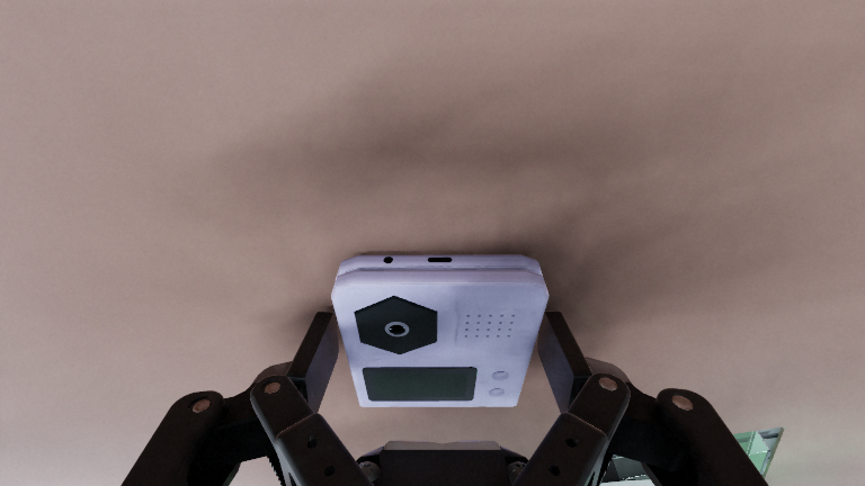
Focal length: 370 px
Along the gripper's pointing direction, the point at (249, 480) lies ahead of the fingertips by 44 mm.
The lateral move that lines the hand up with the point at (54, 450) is 252 mm left.
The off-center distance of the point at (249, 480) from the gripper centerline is 142 mm left.
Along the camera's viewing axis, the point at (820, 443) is 242 mm out.
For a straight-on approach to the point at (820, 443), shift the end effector 250 mm right and 120 mm down.
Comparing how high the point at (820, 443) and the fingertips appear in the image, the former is lower.
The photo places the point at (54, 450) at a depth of 245 mm.
